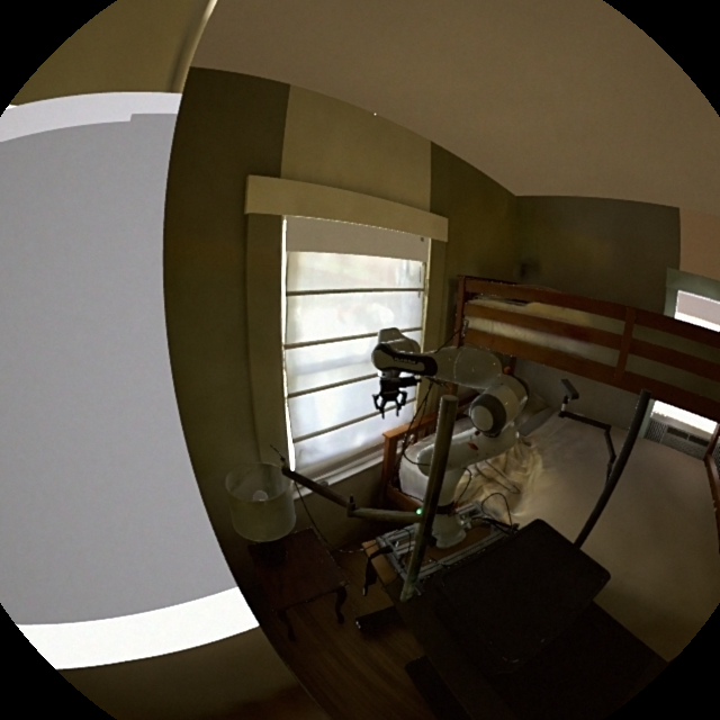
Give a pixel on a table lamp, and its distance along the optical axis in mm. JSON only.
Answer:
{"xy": [268, 506], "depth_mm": 969}

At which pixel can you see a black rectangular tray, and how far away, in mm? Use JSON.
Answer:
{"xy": [550, 574], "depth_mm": 621}

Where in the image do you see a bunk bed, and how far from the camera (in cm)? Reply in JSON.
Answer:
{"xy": [567, 362], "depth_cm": 129.1}

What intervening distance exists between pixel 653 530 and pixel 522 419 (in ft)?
4.024

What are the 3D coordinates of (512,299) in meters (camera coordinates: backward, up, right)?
(-1.636, 0.366, 0.927)

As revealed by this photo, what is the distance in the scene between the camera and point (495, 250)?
2128 millimetres

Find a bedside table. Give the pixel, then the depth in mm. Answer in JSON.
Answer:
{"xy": [308, 584], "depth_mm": 1063}

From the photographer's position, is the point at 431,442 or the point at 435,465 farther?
the point at 431,442

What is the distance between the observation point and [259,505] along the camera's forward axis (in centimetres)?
95.3

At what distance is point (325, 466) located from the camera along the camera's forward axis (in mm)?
1544

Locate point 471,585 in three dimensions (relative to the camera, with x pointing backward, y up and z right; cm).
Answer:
(-64.5, -64.6, 32.0)

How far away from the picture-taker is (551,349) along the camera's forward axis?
1362 mm

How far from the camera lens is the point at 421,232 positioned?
1.525 m

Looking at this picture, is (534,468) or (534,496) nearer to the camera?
(534,496)

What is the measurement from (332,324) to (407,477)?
97.8cm

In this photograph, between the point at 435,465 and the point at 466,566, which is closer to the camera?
the point at 435,465

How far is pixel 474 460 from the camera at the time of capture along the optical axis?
0.826m

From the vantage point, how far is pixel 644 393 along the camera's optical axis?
1.786 ft

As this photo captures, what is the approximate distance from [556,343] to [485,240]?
105.1cm

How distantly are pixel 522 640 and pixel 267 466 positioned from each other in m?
1.142

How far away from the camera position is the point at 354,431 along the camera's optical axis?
1.583 meters
